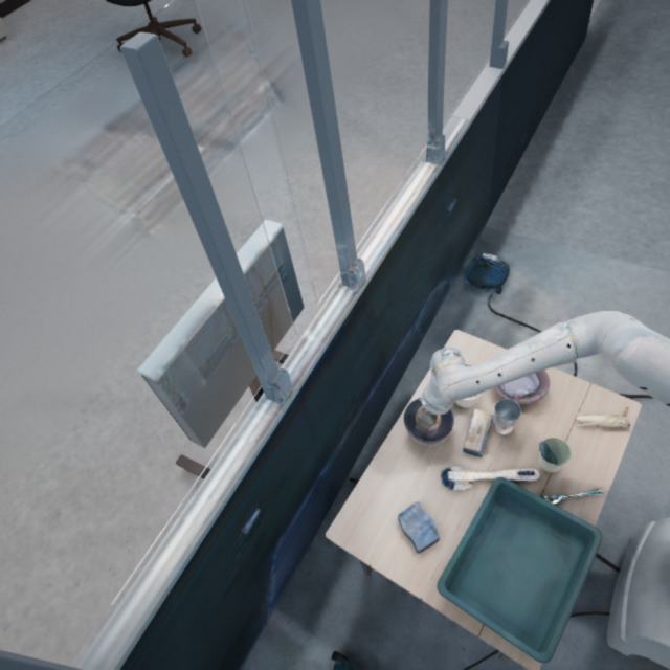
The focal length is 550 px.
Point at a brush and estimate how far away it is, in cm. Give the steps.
Pixel: (460, 476)
Edges: (441, 479), (522, 469)
Apparent span = sqrt((522 - 441)^2 + (479 - 469)^2) = 82 px
Real span ≈ 22.1 cm
Distance from the camera = focal length * real span / apparent span = 550 * 22.1 / 82 = 148.2 cm
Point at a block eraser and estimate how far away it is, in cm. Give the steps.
Pixel: (476, 441)
Edges: (471, 454), (484, 411)
Apparent span = sqrt((484 - 471)^2 + (454 - 411)^2) = 45 px
Real span ≈ 13.4 cm
Distance from the camera = focal length * real span / apparent span = 550 * 13.4 / 45 = 163.8 cm
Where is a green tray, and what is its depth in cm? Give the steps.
Pixel: (536, 572)
Edges: (489, 628), (557, 506)
Apparent span = sqrt((557 - 489)^2 + (628 - 506)^2) = 140 px
Real span ≈ 33.9 cm
Distance from the camera = focal length * real span / apparent span = 550 * 33.9 / 140 = 133.2 cm
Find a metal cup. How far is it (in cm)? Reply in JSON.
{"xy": [504, 410], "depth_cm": 157.9}
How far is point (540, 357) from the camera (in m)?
1.237
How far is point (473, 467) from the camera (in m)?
1.542
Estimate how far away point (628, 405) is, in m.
1.594
